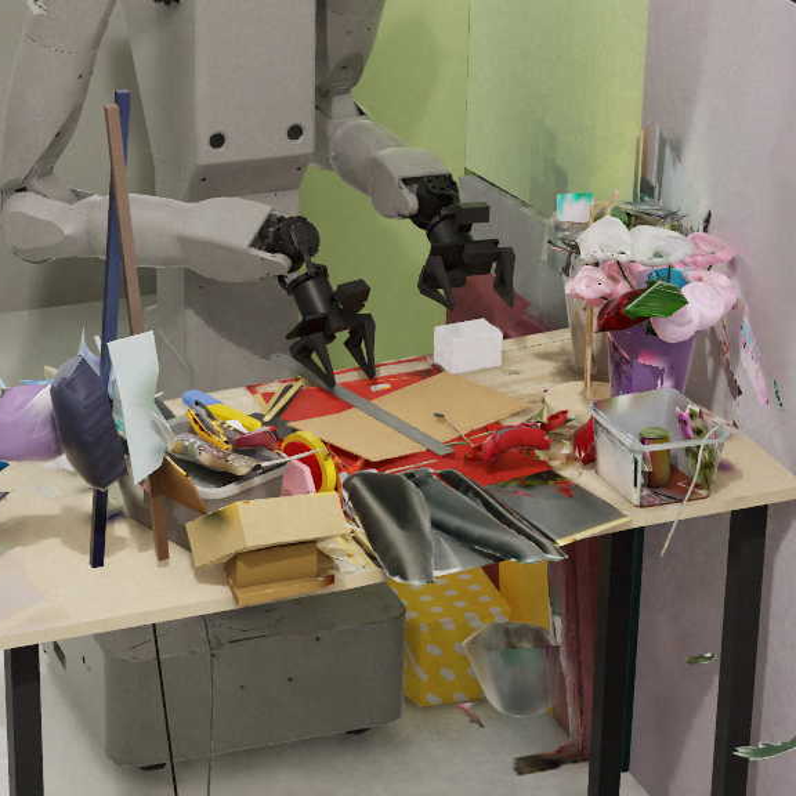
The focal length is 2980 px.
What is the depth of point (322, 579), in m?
3.69
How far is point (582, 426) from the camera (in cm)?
403.8
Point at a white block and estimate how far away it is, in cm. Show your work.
Position in the image: (471, 342)
Edges: (433, 351), (502, 340)
Size in pixels = √((502 - 433)² + (351 - 340)²) = 70 px
Actual size ≈ 10.2 cm
Distance from the camera = focal length · actual size / size in pixels = 2980 · 10.2 / 70 = 434.2 cm
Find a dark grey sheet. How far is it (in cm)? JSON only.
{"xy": [545, 505], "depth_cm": 391.4}
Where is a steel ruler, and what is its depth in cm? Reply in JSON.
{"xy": [395, 420], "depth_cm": 414.7}
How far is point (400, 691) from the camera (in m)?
4.78
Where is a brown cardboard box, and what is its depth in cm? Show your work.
Position in the image: (261, 546)
Edges: (237, 605), (261, 498)
Size in pixels = √((261 - 237)² + (605 - 498)²) = 110 px
Actual size ≈ 13.4 cm
Distance from the camera = focal length · actual size / size in pixels = 2980 · 13.4 / 110 = 363.0 cm
